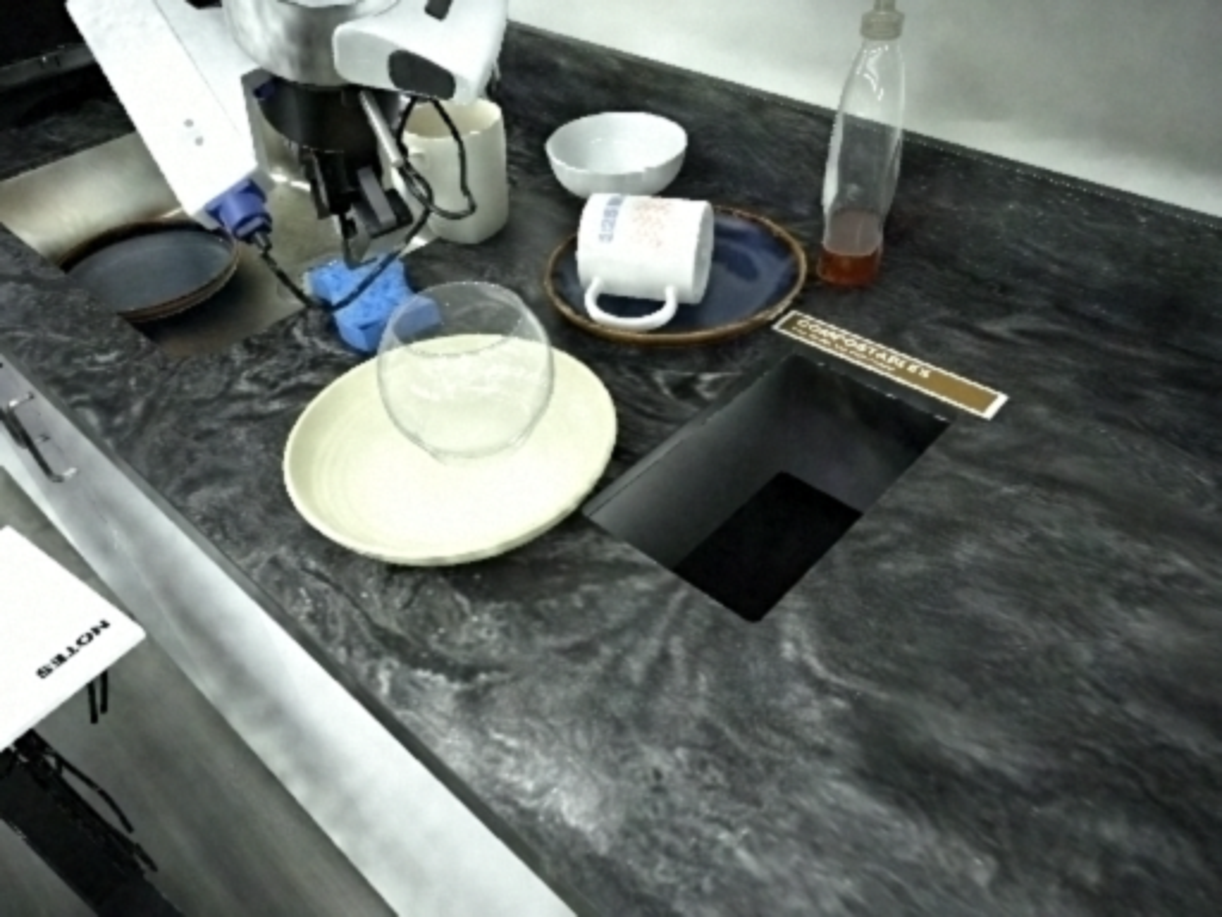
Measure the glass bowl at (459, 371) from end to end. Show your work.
True size ≈ 13.0 cm
Endpoints: (465, 281), (465, 467)
Apparent size = 467 - 281 = 186 px
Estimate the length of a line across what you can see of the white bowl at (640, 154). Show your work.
True size ≈ 14.0 cm
Endpoints: (549, 159), (684, 149)
Apparent size = sqrt((684 - 549)^2 + (159 - 149)^2) = 135 px
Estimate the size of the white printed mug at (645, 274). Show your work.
True size ≈ 11.0 cm
Endpoints: (645, 195), (645, 331)
Apparent size = 331 - 195 = 136 px
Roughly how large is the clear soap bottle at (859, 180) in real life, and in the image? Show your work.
True size ≈ 19.2 cm
Endpoints: (843, 283), (883, 40)
Apparent size = sqrt((883 - 843)^2 + (283 - 40)^2) = 246 px
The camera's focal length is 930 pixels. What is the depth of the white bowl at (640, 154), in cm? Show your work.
Distance from the camera = focal length * true size / apparent size = 930 * 14.0 / 135 = 96.4 cm
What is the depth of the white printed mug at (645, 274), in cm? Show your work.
Distance from the camera = focal length * true size / apparent size = 930 * 11.0 / 136 = 75.2 cm
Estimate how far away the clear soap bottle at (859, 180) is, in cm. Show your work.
Distance from the camera = focal length * true size / apparent size = 930 * 19.2 / 246 = 72.6 cm
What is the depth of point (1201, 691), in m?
0.504
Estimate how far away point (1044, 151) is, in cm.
72.6
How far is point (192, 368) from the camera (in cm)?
77.1
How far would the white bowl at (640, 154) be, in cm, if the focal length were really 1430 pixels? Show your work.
Distance from the camera = focal length * true size / apparent size = 1430 * 14.0 / 135 = 148.3 cm
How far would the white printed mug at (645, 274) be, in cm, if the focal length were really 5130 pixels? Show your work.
Distance from the camera = focal length * true size / apparent size = 5130 * 11.0 / 136 = 414.9 cm
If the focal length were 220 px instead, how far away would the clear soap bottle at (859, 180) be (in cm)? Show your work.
Distance from the camera = focal length * true size / apparent size = 220 * 19.2 / 246 = 17.2 cm
